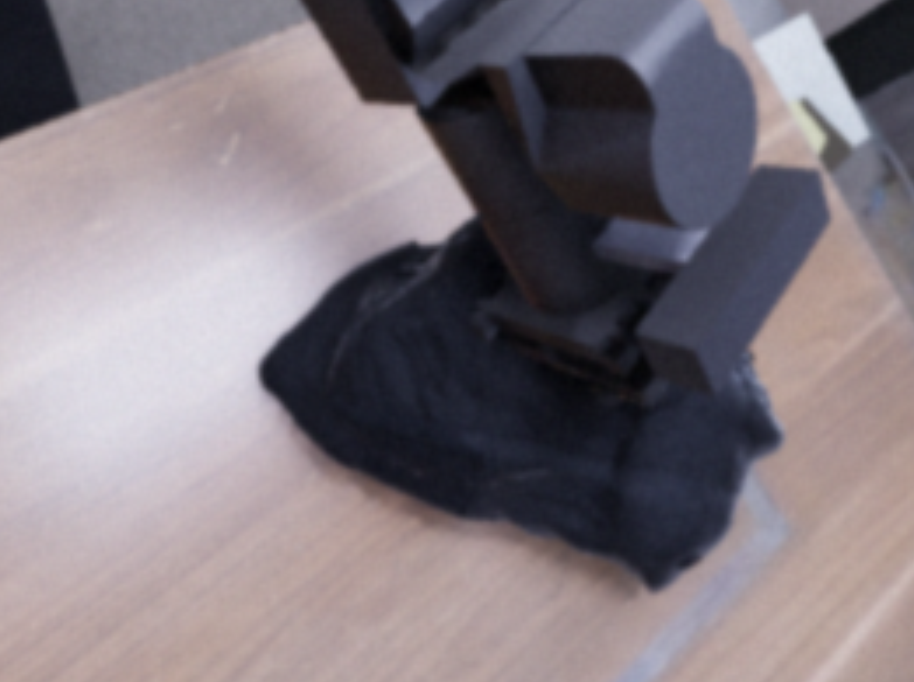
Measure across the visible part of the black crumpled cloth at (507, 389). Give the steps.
True size ≈ 25.5 cm
Edge pixels: (319, 297), (738, 502)
Apparent size = √((738 − 319)² + (502 − 297)²) = 466 px
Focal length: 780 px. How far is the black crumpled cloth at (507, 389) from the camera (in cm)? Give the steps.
Distance = focal length × true size / apparent size = 780 × 25.5 / 466 = 42.7 cm
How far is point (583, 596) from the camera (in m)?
0.494
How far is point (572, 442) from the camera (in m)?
0.401
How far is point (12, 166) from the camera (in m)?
0.413
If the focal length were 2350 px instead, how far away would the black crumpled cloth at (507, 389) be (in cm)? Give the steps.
Distance = focal length × true size / apparent size = 2350 × 25.5 / 466 = 128.6 cm
